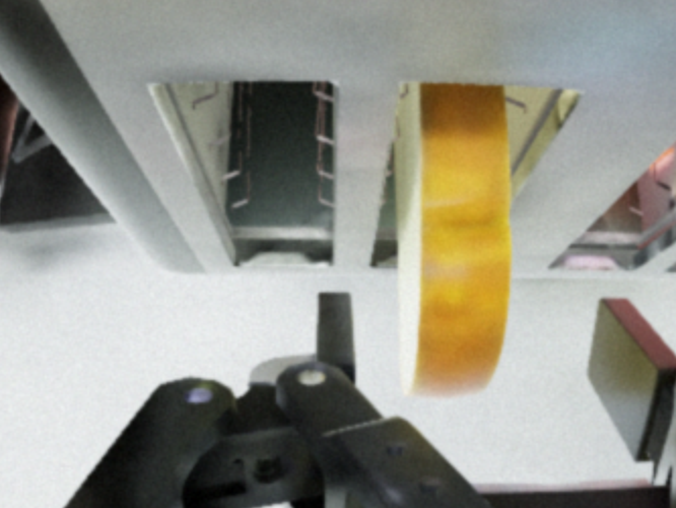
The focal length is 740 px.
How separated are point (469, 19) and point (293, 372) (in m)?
0.065

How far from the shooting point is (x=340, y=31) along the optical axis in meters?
0.121

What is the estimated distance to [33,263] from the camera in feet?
1.563

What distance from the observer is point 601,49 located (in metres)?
0.122

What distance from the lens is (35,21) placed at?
0.115 metres

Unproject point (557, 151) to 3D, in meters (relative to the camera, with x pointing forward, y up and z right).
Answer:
(0.165, 0.024, 0.051)

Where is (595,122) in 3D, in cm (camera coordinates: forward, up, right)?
(15.0, 2.9, 5.5)

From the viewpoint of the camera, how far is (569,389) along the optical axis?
1.276ft

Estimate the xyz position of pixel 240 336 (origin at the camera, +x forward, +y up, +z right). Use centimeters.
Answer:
(43.3, -4.8, -5.8)

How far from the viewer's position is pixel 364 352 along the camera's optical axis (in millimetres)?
417

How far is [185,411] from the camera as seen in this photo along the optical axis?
11.0 cm

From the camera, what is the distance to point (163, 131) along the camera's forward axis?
157mm

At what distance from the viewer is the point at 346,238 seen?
232mm
